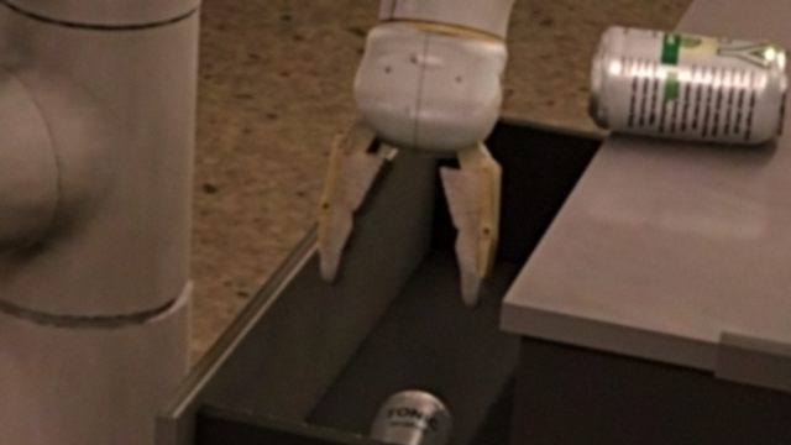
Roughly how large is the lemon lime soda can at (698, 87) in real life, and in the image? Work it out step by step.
Real span ≈ 12.1 cm
Edges: (590, 77), (786, 95)
Span in pixels = √((786 − 590)² + (95 − 77)²) = 197 px
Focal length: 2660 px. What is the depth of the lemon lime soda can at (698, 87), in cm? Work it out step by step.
Depth = focal length × real span / span in pixels = 2660 × 12.1 / 197 = 163.4 cm
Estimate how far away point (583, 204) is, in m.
1.569
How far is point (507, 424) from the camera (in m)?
1.827
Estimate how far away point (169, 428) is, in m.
1.540
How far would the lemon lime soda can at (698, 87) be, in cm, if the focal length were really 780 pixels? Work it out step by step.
Depth = focal length × real span / span in pixels = 780 × 12.1 / 197 = 47.9 cm
